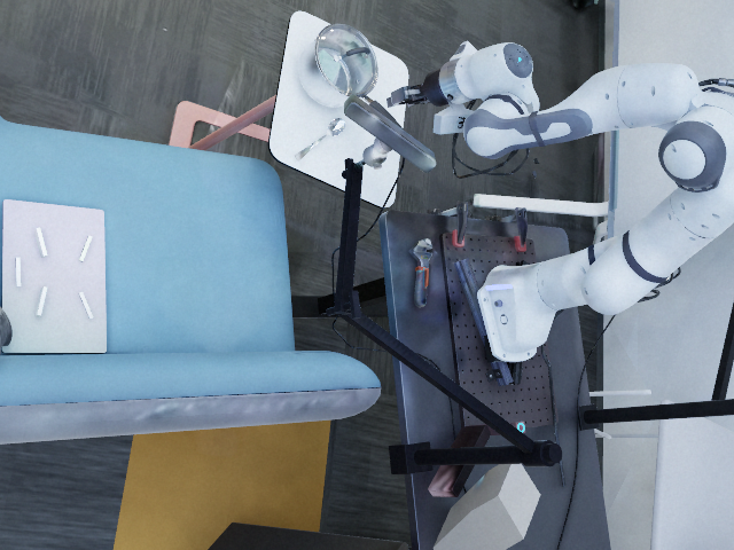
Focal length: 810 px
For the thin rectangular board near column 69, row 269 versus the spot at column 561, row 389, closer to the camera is the thin rectangular board near column 69, row 269.
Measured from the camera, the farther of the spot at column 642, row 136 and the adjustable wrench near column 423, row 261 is the spot at column 642, row 136.
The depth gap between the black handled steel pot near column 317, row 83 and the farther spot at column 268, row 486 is 49 centimetres.
